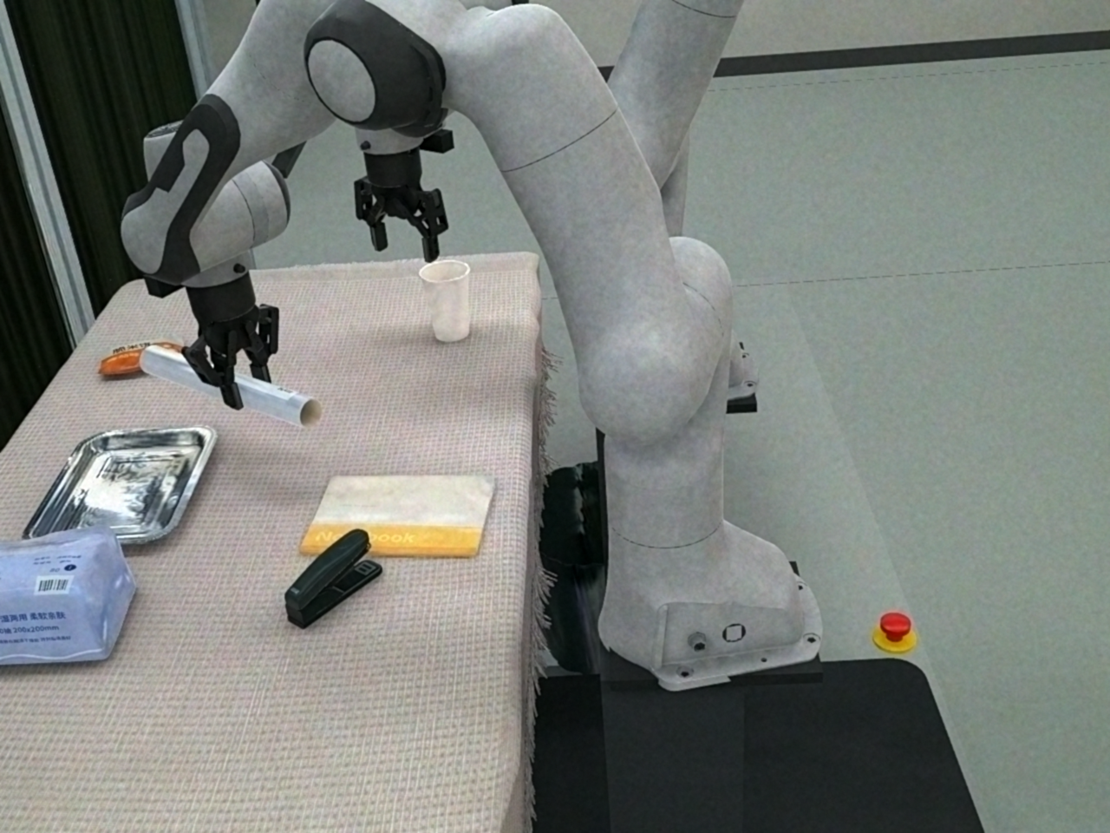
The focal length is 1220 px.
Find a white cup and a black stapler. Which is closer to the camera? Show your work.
White cup: pixel (451, 305), depth ≈ 178.6 cm
Black stapler: pixel (336, 585), depth ≈ 132.8 cm
Comparison: 132.8 < 178.6
Closer: black stapler
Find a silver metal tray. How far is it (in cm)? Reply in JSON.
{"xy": [100, 491], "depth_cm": 153.5}
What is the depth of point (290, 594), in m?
1.272
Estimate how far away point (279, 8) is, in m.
1.026
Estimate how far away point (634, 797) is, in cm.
127.6
